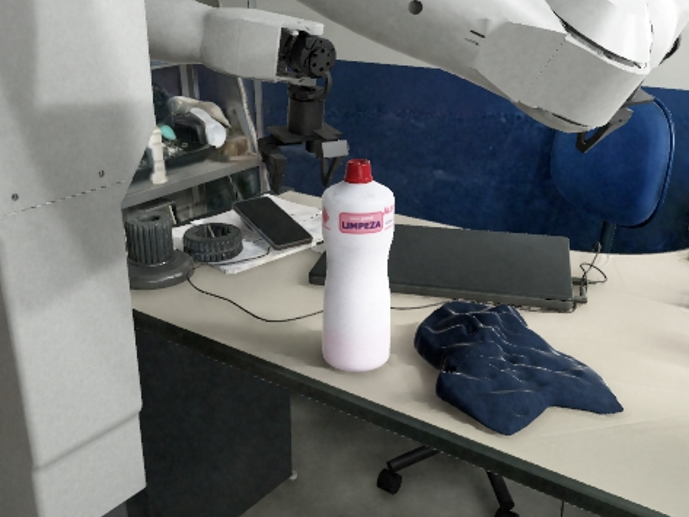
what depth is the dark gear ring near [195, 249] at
124.7 centimetres.

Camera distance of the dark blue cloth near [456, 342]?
93.1 centimetres.

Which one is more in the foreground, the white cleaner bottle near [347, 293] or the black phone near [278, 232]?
The white cleaner bottle.

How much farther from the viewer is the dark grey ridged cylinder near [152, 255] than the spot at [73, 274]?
35.3 centimetres.

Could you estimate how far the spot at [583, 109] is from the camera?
63.9 centimetres.

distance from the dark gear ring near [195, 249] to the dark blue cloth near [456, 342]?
50.0 centimetres.

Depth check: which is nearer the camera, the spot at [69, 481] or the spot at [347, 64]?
The spot at [69, 481].

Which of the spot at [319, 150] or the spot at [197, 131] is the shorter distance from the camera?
The spot at [319, 150].

